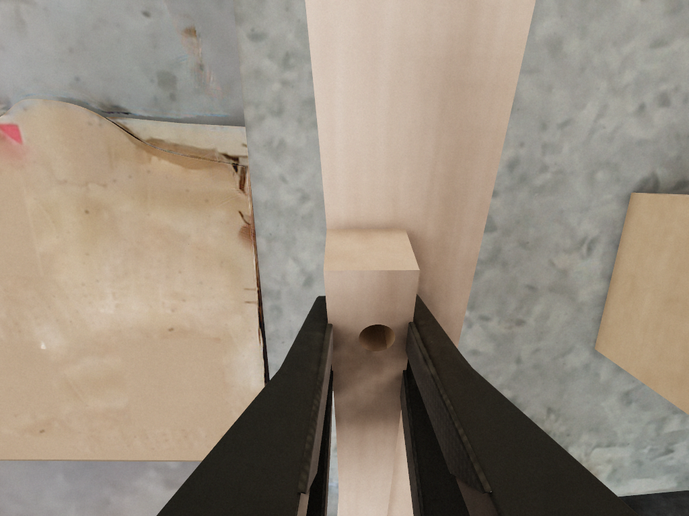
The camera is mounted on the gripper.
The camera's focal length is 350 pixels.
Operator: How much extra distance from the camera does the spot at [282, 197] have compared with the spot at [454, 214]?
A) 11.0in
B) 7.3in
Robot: B
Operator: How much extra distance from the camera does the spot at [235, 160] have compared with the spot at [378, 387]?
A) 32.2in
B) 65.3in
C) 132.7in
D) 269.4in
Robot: A
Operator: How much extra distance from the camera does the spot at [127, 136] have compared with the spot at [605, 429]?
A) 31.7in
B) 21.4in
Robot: B
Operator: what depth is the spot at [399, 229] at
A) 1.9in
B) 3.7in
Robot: B
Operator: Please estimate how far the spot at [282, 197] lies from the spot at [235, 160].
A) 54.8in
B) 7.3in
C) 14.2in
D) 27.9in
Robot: D
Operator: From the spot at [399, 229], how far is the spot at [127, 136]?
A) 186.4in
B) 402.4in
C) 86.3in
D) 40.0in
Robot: D
